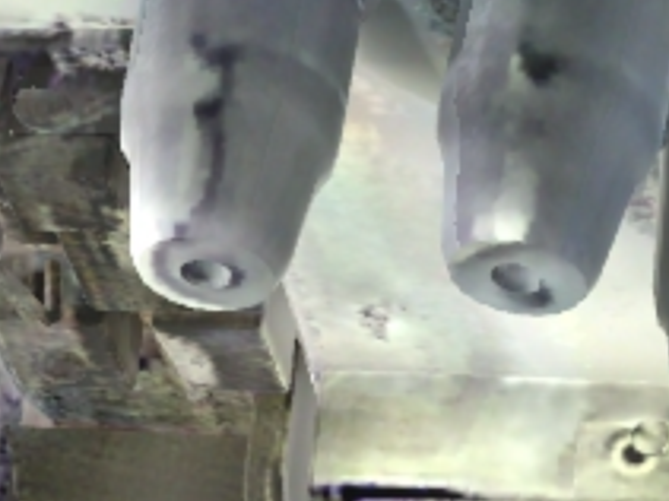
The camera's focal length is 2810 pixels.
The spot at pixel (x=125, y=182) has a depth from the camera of 32.2 centimeters.
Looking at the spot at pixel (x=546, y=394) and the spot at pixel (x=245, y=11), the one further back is the spot at pixel (x=546, y=394).
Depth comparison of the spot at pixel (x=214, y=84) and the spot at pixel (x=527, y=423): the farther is the spot at pixel (x=527, y=423).
